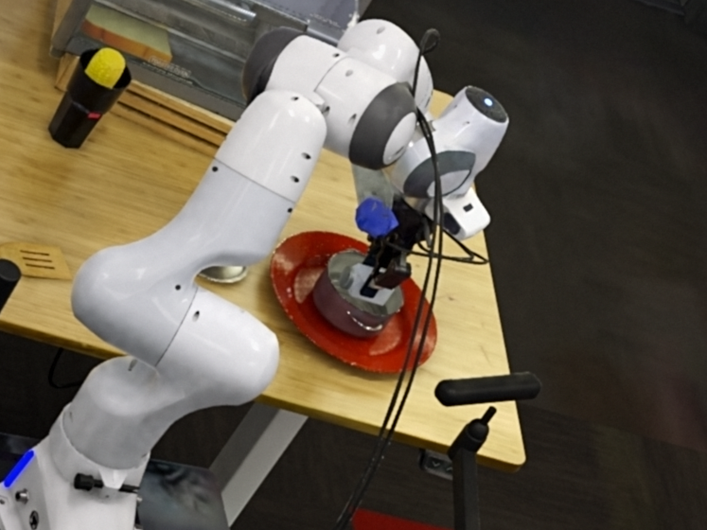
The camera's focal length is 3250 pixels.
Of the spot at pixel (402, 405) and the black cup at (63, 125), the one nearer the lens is the spot at pixel (402, 405).
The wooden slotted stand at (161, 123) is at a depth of 4.53 metres.
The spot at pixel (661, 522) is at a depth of 5.87 metres.
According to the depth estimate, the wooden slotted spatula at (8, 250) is 4.20 metres from the camera.
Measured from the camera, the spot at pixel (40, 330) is 4.14 metres away.
